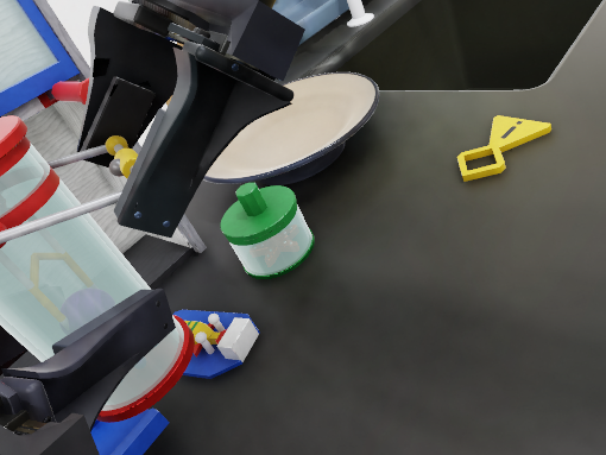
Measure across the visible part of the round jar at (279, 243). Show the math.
Physical span ≈ 6.5 cm
Opposite edges: (242, 263), (310, 228)
Span in the image = sqrt((310 - 242)^2 + (263 - 228)^2) = 76 px
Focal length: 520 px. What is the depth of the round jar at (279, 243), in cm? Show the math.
Depth = focal length * physical span / span in the image = 520 * 6.5 / 76 = 44.5 cm
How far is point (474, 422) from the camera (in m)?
0.288
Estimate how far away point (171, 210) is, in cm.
19.7
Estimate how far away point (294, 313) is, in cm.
40.3
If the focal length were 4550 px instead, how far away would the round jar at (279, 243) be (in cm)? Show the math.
Depth = focal length * physical span / span in the image = 4550 * 6.5 / 76 = 389.1 cm
